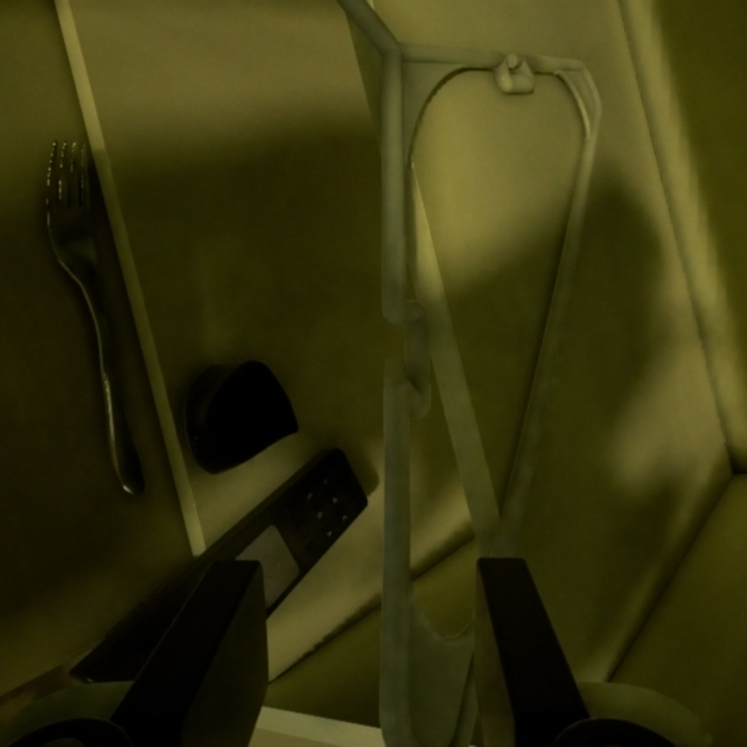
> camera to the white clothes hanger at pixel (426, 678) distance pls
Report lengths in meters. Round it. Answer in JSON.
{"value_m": 0.18}
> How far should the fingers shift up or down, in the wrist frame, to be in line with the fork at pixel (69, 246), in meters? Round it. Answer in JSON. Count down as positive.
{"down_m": -0.07}
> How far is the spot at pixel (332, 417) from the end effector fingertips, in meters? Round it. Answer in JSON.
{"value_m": 0.35}
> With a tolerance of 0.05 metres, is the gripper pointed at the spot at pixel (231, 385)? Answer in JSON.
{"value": false}
